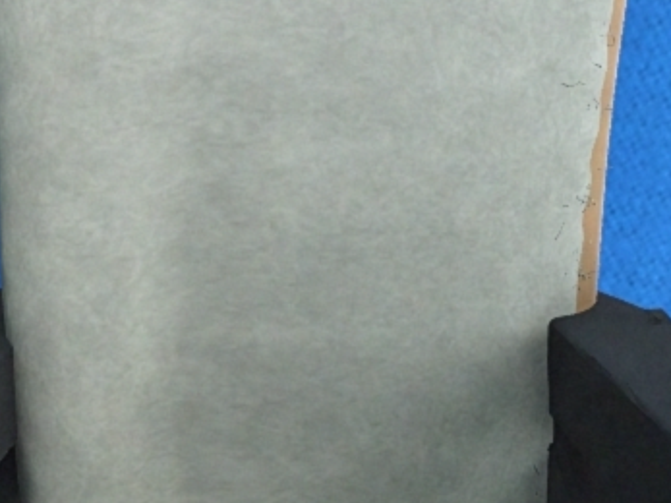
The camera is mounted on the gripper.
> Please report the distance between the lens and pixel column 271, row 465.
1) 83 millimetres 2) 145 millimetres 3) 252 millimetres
2)
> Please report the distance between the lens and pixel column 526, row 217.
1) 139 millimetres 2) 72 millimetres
1)
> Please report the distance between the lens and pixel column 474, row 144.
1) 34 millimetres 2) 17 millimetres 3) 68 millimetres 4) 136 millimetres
4)
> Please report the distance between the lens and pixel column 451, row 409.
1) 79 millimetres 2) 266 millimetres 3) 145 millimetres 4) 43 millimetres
3)
